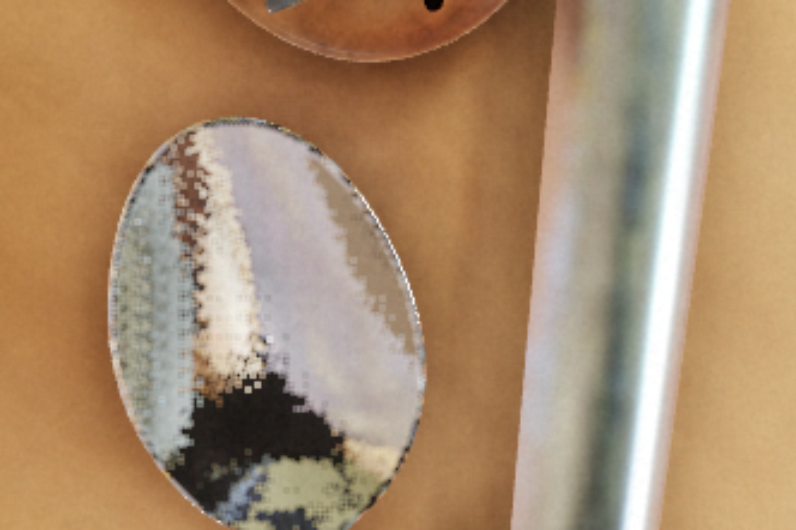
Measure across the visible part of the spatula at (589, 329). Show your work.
True size ~ 1.8 cm
Edge pixels: (530, 322), (685, 342)
Apparent size = sqrt((685 - 530)**2 + (342 - 322)**2) = 156 px
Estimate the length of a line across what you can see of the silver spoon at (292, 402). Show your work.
True size ~ 4.2 cm
Edge pixels: (169, 479), (420, 323)
Apparent size = sqrt((420 - 169)**2 + (479 - 323)**2) = 296 px
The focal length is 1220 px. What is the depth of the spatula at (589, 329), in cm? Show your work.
Depth = focal length * true size / apparent size = 1220 * 1.8 / 156 = 14.1 cm
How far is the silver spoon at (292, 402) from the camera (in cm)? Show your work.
Depth = focal length * true size / apparent size = 1220 * 4.2 / 296 = 17.3 cm
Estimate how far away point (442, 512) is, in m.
0.179
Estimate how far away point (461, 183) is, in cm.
16.5
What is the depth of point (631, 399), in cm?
14.4
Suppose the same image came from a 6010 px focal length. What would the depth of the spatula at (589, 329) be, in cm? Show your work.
Depth = focal length * true size / apparent size = 6010 * 1.8 / 156 = 69.3 cm
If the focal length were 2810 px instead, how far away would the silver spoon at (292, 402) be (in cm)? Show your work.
Depth = focal length * true size / apparent size = 2810 * 4.2 / 296 = 39.9 cm
